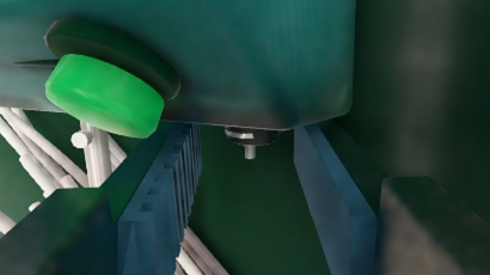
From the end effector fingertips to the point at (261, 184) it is 3 centimetres.
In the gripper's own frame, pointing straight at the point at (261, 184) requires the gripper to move down.
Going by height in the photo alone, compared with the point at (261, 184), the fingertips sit higher.
